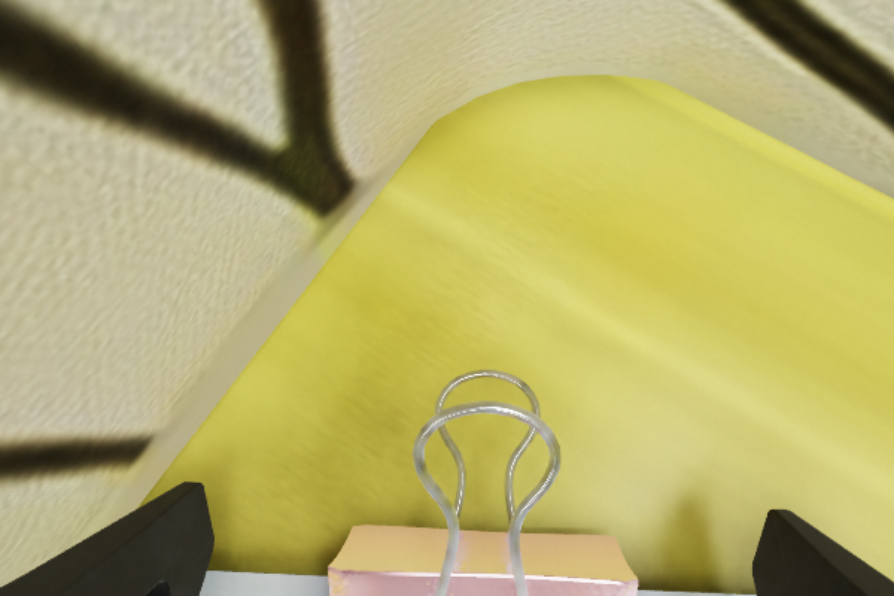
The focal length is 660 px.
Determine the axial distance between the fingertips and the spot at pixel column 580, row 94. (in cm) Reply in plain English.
Measured along the approach axis, the fingertips are short of the spot at pixel column 580, row 94 by 8.4 centimeters.

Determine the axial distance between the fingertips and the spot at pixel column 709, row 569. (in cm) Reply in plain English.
Measured along the approach axis, the fingertips are short of the spot at pixel column 709, row 569 by 0.9 centimeters.

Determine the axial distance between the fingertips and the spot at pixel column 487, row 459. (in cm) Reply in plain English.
Measured along the approach axis, the fingertips are short of the spot at pixel column 487, row 459 by 2.3 centimeters.

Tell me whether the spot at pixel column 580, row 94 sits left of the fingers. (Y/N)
N

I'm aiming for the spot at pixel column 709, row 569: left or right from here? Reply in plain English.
Aligning the TCP with the spot at pixel column 709, row 569 requires a shift to the right.

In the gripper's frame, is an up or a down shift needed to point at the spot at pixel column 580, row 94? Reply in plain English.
To aim directly at the spot at pixel column 580, row 94, the end effector must shift, in its own frame, up.

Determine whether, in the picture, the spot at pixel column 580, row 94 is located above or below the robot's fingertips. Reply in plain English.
In the picture, the spot at pixel column 580, row 94 is above the robot's fingertips.

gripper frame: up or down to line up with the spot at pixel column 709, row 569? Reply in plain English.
In gripper coordinates, pointing straight at the spot at pixel column 709, row 569 requires the gripper to move down.

